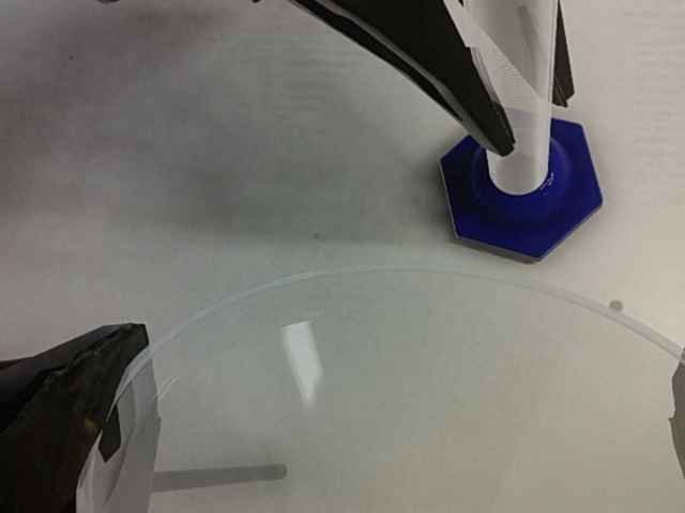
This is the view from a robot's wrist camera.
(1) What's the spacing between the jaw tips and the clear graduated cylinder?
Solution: 98 millimeters
